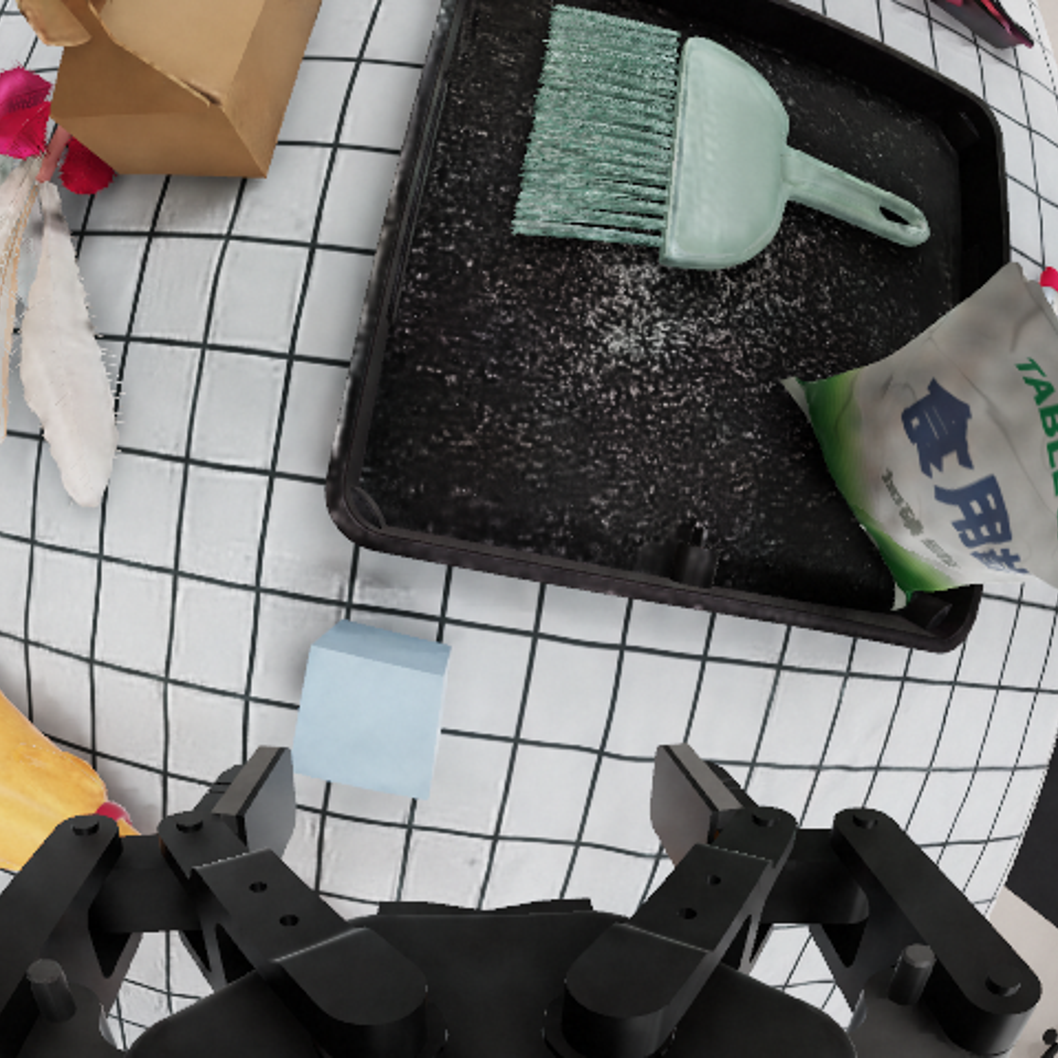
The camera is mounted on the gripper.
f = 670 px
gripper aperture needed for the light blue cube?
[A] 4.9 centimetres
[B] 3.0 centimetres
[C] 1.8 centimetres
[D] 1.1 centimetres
A
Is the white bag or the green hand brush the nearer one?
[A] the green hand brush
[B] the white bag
B
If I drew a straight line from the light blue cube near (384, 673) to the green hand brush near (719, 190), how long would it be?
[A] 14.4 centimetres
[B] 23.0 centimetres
B
